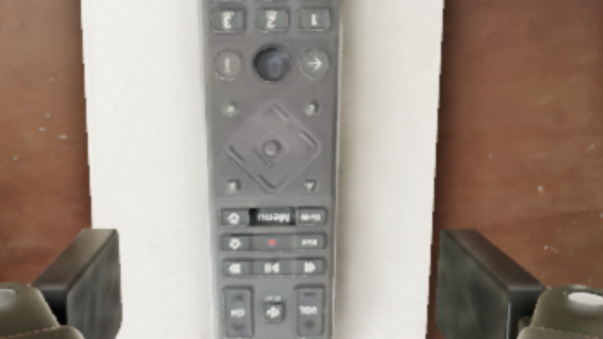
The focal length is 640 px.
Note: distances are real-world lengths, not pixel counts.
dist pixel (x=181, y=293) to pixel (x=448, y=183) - 10.8 cm
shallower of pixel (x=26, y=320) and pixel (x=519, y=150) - pixel (x=26, y=320)
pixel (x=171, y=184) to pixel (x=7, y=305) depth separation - 14.7 cm
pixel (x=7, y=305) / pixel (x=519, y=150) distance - 20.2 cm
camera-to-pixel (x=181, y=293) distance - 23.7 cm
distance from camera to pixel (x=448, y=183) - 24.4 cm
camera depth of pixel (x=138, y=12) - 21.6 cm
